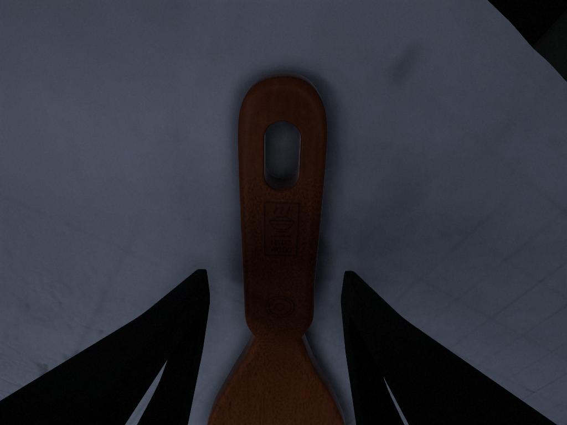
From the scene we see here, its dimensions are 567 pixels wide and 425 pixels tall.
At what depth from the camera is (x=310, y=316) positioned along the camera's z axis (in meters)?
0.127

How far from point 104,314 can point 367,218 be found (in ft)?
0.365

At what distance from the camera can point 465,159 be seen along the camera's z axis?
0.105 m

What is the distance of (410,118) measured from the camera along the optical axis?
98mm

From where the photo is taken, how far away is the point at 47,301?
0.136m

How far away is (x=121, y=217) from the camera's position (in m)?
0.116

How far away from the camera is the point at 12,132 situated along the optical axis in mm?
101

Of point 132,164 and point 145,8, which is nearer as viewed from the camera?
point 145,8

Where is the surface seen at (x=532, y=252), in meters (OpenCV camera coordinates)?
(0.089, 0.014, 0.123)

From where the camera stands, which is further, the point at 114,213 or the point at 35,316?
the point at 35,316

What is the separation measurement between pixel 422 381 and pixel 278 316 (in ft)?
0.241

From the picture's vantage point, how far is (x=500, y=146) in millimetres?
102

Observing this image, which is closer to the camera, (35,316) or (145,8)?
(145,8)

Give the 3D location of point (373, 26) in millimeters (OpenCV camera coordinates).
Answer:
(23, -47, 86)

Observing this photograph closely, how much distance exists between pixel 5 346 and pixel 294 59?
0.557ft

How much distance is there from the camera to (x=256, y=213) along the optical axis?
0.341 feet

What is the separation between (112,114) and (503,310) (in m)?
0.158
